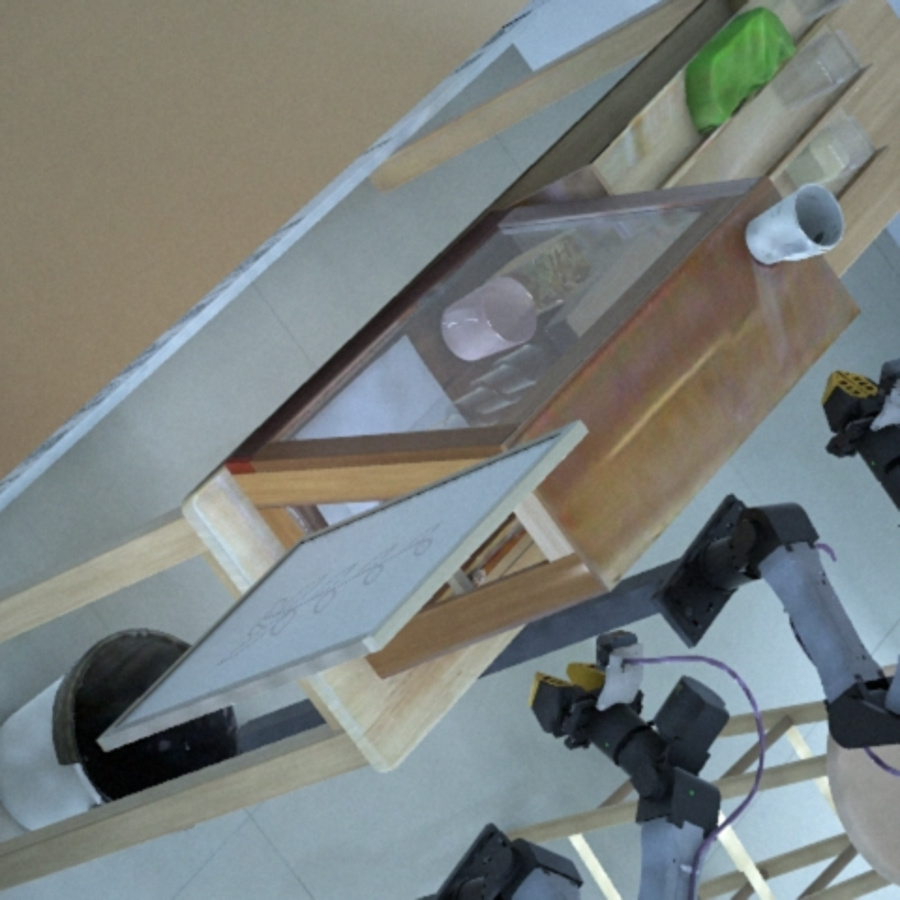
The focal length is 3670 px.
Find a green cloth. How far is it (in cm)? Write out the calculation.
Location: (711, 77)
Opposite edges: (708, 43), (753, 91)
Span in the image = √((753 - 708)² + (91 - 43)²) = 66 px
True span ≈ 8.2 cm
Depth = focal length · true span / span in the image = 3670 · 8.2 / 66 = 456.0 cm
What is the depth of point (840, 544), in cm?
616.4
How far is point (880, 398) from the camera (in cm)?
430.6
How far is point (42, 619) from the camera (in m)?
4.425
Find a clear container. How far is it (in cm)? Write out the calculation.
Location: (799, 85)
Opposite edges: (776, 95), (852, 44)
Span in the image = √((852 - 776)² + (95 - 44)²) = 92 px
True span ≈ 11.7 cm
Depth = focal length · true span / span in the image = 3670 · 11.7 / 92 = 466.7 cm
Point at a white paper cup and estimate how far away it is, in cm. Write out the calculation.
Location: (814, 222)
Opposite edges: (757, 258), (836, 202)
Span in the image = √((836 - 757)² + (258 - 202)²) = 97 px
True span ≈ 10.9 cm
Depth = focal length · true span / span in the image = 3670 · 10.9 / 97 = 412.4 cm
